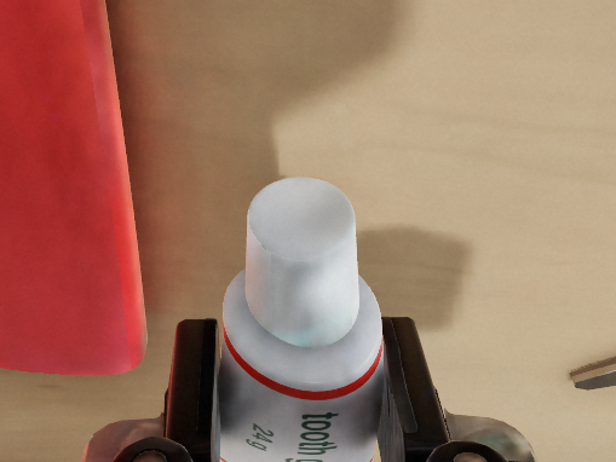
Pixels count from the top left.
Q: Camera-wise, the spot at pixel (x=237, y=369) or the red case seen at (x=22, y=161), which is closer?
A: The spot at pixel (x=237, y=369).
Q: Distance of the spot at pixel (x=287, y=358) from the lens?
A: Around 0.128m.
Q: Is it the spot at pixel (x=311, y=350) or the spot at pixel (x=29, y=63) that's closer to the camera?
A: The spot at pixel (x=311, y=350).
Q: Checking: how far is the red case seen at (x=22, y=161) from the spot at pixel (x=3, y=46)?
A: Around 0.024m.
